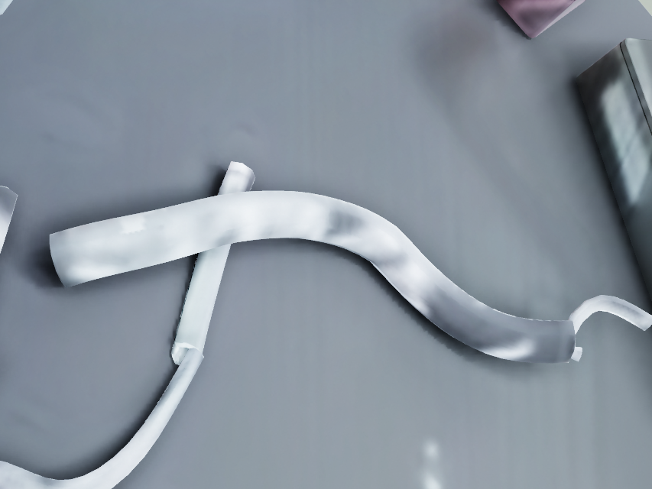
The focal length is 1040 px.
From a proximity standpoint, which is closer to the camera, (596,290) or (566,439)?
(566,439)

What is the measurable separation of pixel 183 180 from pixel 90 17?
0.172 feet

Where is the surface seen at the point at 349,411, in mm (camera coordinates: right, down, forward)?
(6, 43, 270)

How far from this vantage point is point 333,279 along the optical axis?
0.934 ft

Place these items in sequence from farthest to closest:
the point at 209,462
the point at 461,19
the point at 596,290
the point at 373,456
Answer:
the point at 461,19
the point at 596,290
the point at 373,456
the point at 209,462

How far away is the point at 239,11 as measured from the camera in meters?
0.308

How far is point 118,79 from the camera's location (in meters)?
0.278

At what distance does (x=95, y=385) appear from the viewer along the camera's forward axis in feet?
0.792

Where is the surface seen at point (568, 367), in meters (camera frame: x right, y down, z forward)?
(0.072, 0.037, 0.311)

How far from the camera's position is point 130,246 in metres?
0.241

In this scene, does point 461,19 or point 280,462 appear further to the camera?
point 461,19

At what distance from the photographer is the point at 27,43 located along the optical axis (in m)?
0.270

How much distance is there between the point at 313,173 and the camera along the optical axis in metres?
0.296

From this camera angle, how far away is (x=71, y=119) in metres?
0.267

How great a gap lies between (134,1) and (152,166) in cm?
5.2

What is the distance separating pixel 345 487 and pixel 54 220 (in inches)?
3.86

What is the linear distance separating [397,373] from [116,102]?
0.104m
